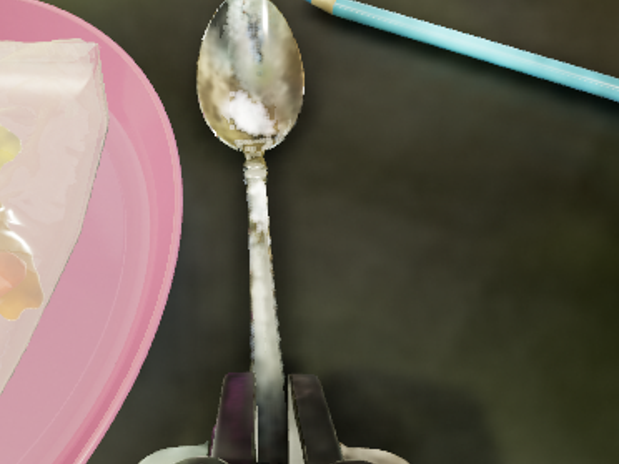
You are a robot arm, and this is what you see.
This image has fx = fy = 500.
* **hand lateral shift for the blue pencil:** right: 0.093 metres
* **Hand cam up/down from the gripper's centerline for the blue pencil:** up
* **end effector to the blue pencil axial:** 0.060 metres
